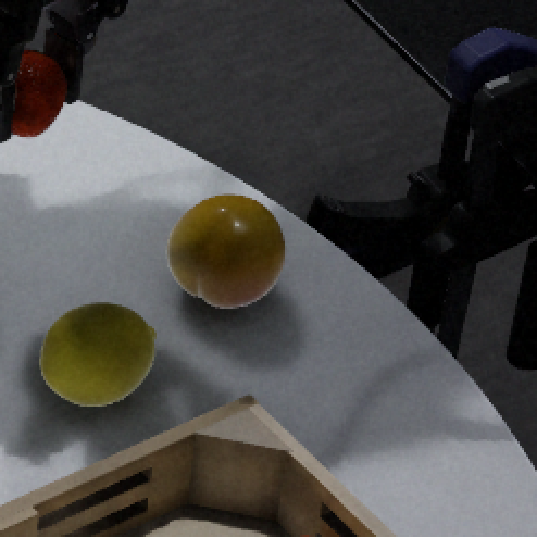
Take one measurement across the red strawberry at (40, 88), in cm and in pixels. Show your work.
Real size ~ 4.5 cm
Edge pixels: (36, 136), (44, 52)
Apparent size = sqrt((44 - 36)**2 + (136 - 52)**2) = 84 px
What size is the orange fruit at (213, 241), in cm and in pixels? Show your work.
Real size ~ 6.1 cm
Edge pixels: (176, 223), (280, 275)
Apparent size = sqrt((280 - 176)**2 + (275 - 223)**2) = 116 px
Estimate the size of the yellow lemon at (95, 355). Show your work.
Real size ~ 5.4 cm
Edge pixels: (73, 401), (121, 305)
Apparent size = sqrt((121 - 73)**2 + (401 - 305)**2) = 107 px
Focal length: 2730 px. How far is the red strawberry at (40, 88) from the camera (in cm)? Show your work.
Depth = focal length * real size / apparent size = 2730 * 4.5 / 84 = 146.2 cm
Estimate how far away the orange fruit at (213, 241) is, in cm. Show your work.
Depth = focal length * real size / apparent size = 2730 * 6.1 / 116 = 143.6 cm
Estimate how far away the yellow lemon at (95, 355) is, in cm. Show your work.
Depth = focal length * real size / apparent size = 2730 * 5.4 / 107 = 137.8 cm
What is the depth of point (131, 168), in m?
1.531
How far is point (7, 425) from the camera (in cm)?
138.1
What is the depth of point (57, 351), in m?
1.361
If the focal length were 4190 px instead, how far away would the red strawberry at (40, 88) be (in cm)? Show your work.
Depth = focal length * real size / apparent size = 4190 * 4.5 / 84 = 224.5 cm
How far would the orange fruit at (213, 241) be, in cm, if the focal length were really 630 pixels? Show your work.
Depth = focal length * real size / apparent size = 630 * 6.1 / 116 = 33.1 cm
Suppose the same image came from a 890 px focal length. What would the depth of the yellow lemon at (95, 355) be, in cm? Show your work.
Depth = focal length * real size / apparent size = 890 * 5.4 / 107 = 44.9 cm
